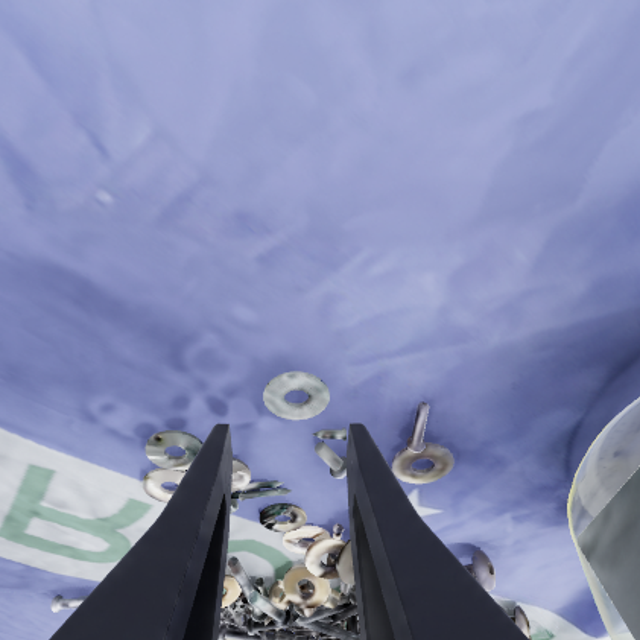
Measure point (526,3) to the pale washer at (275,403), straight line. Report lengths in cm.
Somewhere around 10.0cm.

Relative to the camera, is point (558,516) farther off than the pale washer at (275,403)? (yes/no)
Yes

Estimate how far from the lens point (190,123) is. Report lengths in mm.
99mm or so.

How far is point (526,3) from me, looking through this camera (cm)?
I'd estimate 9.0cm.

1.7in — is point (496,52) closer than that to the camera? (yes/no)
No

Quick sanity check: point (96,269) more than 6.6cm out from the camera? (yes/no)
Yes

